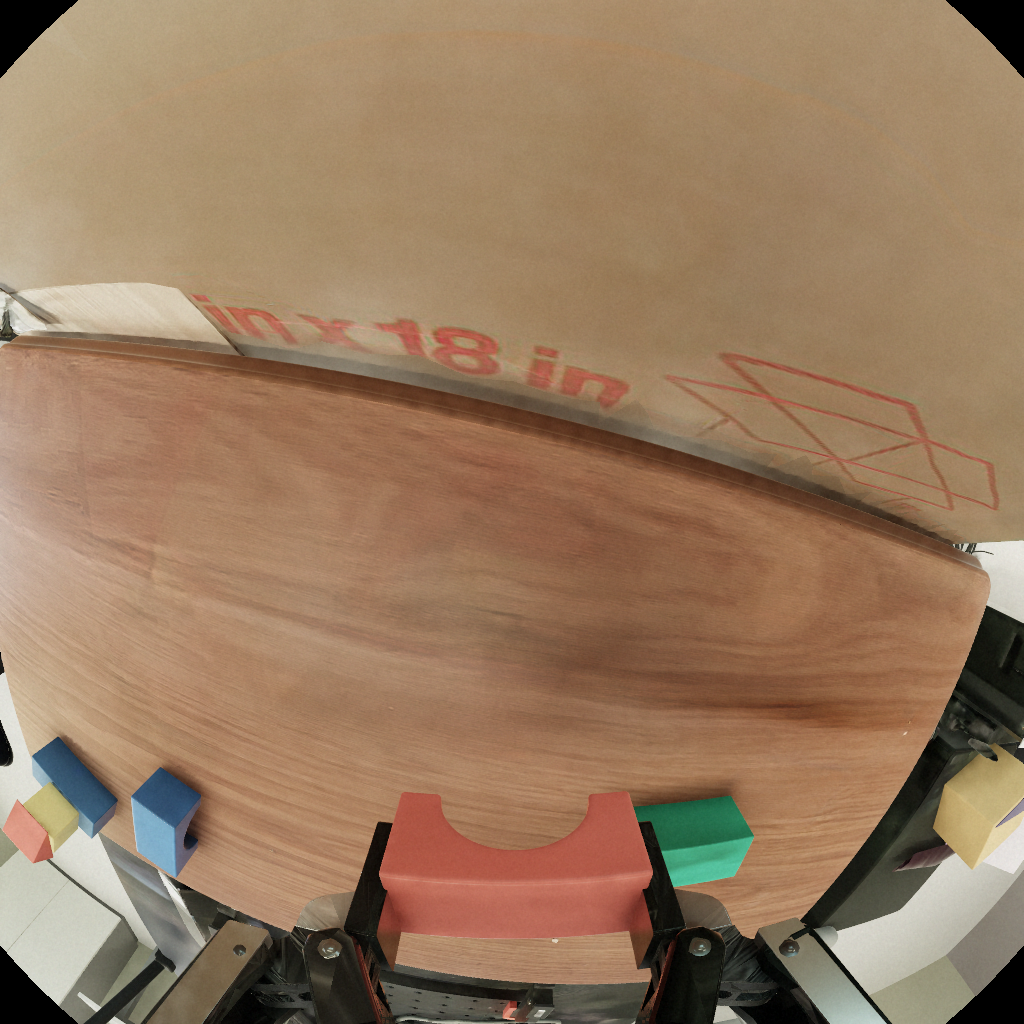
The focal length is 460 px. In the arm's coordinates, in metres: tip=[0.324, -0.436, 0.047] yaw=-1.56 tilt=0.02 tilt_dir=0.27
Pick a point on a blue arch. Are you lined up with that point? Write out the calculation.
Blue arch: pixel (165, 797)
Spot straight below the gripper: (515, 728)
Offset right in the picture ≈ -0.176 m
Offset up in the picture ≈ -0.060 m
Picture right, in the arm's axes = (cos(yaw), sin(yaw)) = (cos(-1.56), sin(-1.56)) = (0.011, -1.000)
Picture up, in the arm's axes = (-sin(yaw), cos(yaw)) = (1.000, 0.011)
Move = offset right × picture right + offset up × picture up = -0.176 × (0.011, -1.000) + (-0.060) × (1.000, 0.011) = (-0.062, 0.175) m
New position = tip + move = (0.324, -0.436) + (-0.062, 0.175) = (0.262, -0.261) m
Distance to move = √((-0.062)² + 0.175²) = 0.186 m
Lined up (within 0.02 m)? 0.186 ≥ 0.02, so no
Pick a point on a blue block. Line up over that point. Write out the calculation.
Blue block: pixel (55, 767)
Spot straight below the gripper: (515, 728)
Offset right in the picture ≈ -0.287 m
Offset up in the picture ≈ -0.076 m
Picture right, in the arm's axes = (cos(yaw), sin(yaw)) = (cos(-1.56), sin(-1.56)) = (0.011, -1.000)
Picture up, in the arm's axes = (-sin(yaw), cos(yaw)) = (1.000, 0.011)
Move = offset right × picture right + offset up × picture up = -0.287 × (0.011, -1.000) + (-0.076) × (1.000, 0.011) = (-0.079, 0.286) m
New position = tip + move = (0.324, -0.436) + (-0.079, 0.286) = (0.245, -0.150) m
Distance to move = √((-0.079)² + 0.286²) = 0.297 m
Already lined up (within 0.02 m)? 0.297 ≥ 0.02, so no
